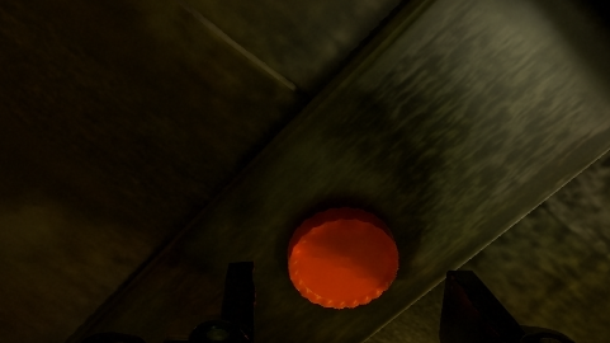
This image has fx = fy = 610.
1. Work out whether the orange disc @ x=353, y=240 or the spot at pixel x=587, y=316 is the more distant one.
the spot at pixel x=587, y=316
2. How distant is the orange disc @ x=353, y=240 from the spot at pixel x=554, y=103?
6.5 cm
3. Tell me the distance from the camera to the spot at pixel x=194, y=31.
15.5 cm
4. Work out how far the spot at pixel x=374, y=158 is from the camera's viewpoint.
17.0 cm
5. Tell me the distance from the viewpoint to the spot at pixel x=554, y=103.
16.6 cm
